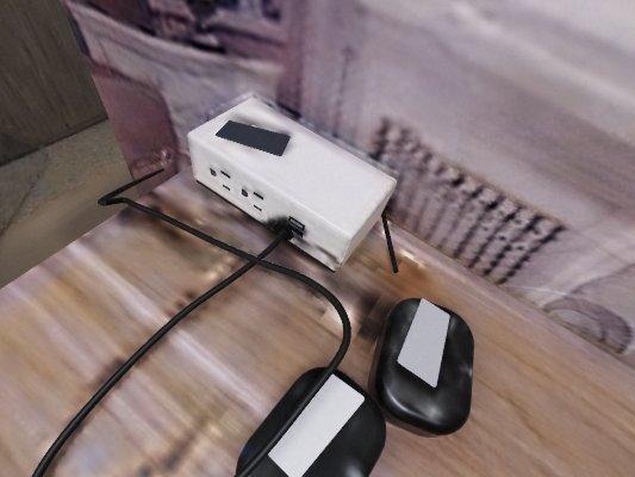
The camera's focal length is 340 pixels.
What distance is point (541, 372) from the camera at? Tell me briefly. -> About 232 millimetres from the camera.
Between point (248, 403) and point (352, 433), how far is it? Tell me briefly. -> ~62 millimetres
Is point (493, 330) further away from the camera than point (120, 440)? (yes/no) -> yes
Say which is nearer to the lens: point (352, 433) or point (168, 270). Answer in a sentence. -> Point (352, 433) is closer to the camera.
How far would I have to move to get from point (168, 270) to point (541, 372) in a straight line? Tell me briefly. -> Somewhere around 263 millimetres.
